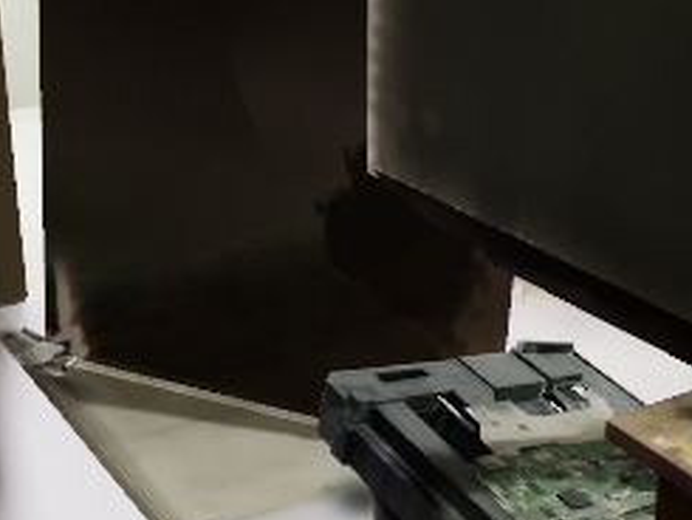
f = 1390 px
**Give the depth of the dark grey printer housing near <450, 436> relative to the camera. Report lengths in feet. Reply in plain English.**
The dark grey printer housing near <450, 436> sits 5.4 feet from the camera.

**Would you say pixel <156, 21> lies more than 14 feet from where the camera is? Answer yes or no.**
no

**Could you estimate how far pixel <343, 334> is from the camera in feet? Reply in plain English.**
The camera sees pixel <343, 334> at a depth of 7.5 feet.

**Does pixel <552, 357> or pixel <396, 156> sit farther from the camera? Reply in plain English.**
As for pixel <552, 357> and pixel <396, 156>, the farther away is pixel <552, 357>.

**Pixel <656, 252> or pixel <475, 281>: which one is nearer the camera? Reply in plain English.**
Between pixel <656, 252> and pixel <475, 281>, the one more in the foreground is pixel <656, 252>.

**I want to know how far pixel <656, 252> is from the dark grey printer housing near <450, 436>. Report lengths in feet. Reply in plain English.**
Measured in 3D, the distance from pixel <656, 252> to the dark grey printer housing near <450, 436> is 2.2 feet.

**depth of pixel <176, 470>
Report lengths in feet. Reply in plain English.**
Looking through the camera, pixel <176, 470> is about 7.4 feet away.

**Determine the distance from pixel <156, 21> to pixel <343, 334>. Report lengths in feet. Reply in plain English.**
Between pixel <156, 21> and pixel <343, 334>, the distance is 2.0 feet.

